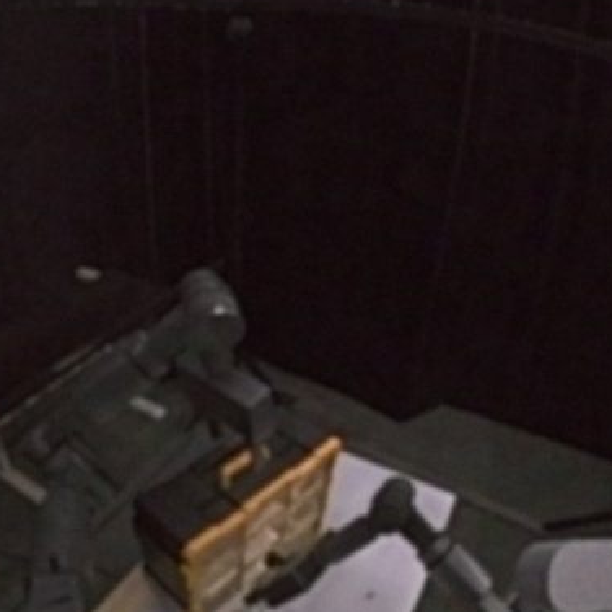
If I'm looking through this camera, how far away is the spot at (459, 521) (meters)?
2.01
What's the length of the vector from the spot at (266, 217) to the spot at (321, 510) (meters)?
1.72
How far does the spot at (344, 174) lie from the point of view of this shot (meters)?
2.26
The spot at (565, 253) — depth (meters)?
2.20
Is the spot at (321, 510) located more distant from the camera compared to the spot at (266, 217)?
no
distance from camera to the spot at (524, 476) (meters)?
2.29
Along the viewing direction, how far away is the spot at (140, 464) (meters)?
2.10
